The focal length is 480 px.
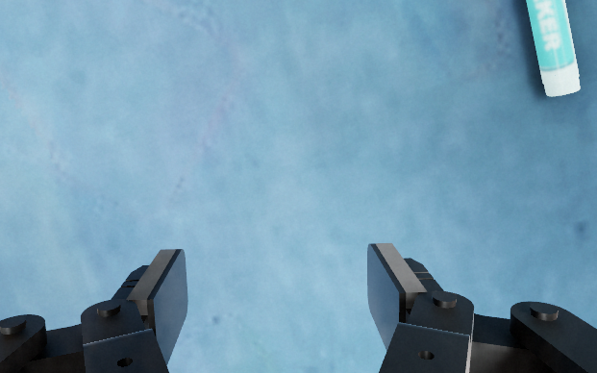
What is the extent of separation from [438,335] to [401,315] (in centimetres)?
3.1

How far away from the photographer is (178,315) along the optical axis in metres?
0.140

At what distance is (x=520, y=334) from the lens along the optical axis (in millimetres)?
102

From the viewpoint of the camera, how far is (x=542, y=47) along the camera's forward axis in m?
0.259

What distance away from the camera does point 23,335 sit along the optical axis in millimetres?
97

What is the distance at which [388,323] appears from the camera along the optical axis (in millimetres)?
129

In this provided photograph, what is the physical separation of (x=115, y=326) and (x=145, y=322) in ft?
0.044

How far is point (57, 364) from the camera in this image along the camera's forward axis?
99 mm

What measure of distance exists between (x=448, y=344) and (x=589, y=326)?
0.115 feet

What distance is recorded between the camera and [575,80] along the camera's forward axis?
260mm

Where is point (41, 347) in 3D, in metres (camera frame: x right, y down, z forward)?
(-0.054, 0.033, 0.100)

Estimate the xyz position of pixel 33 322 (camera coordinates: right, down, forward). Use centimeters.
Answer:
(-5.7, 2.9, 10.2)

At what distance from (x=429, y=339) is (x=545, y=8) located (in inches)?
8.99

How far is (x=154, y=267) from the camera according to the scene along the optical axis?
133 mm

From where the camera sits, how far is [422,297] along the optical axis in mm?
112

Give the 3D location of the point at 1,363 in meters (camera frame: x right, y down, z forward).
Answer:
(-0.055, 0.033, 0.088)
